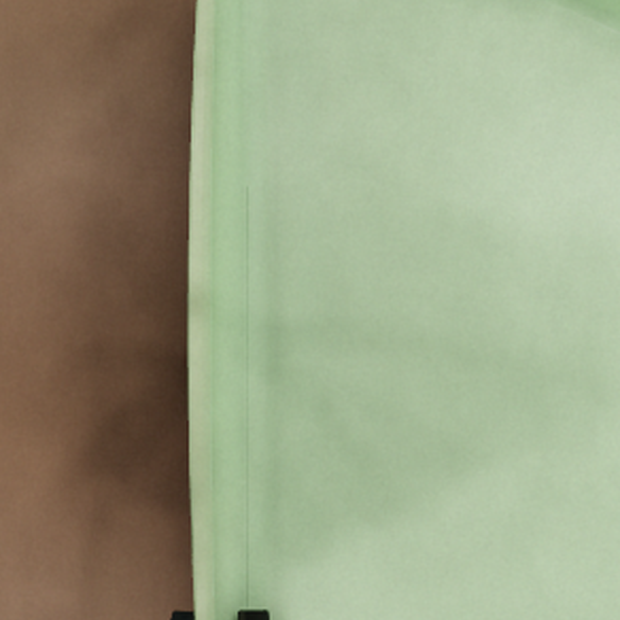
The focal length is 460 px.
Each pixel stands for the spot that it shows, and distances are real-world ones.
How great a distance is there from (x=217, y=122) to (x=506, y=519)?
113 mm

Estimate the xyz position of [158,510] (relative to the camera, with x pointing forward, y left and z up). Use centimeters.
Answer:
(9.8, 3.5, -4.8)

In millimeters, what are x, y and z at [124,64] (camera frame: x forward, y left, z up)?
(102, 46, 65)

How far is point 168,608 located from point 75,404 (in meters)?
0.058

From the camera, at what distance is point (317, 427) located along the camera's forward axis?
9.4 cm

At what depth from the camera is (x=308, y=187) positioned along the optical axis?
96mm

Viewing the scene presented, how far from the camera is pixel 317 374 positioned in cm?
9.4

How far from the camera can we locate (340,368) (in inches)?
3.75

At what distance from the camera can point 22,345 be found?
9.5cm

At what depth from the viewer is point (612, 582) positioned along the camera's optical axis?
0.361ft

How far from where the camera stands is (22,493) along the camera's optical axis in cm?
9.2

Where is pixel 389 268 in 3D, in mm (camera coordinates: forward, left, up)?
(99, -17, 9)

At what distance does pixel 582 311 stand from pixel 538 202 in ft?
0.100

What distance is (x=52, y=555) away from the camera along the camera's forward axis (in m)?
0.092

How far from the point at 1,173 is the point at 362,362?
0.101 m

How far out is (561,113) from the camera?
11.3 centimetres

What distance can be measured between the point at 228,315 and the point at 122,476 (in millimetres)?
49
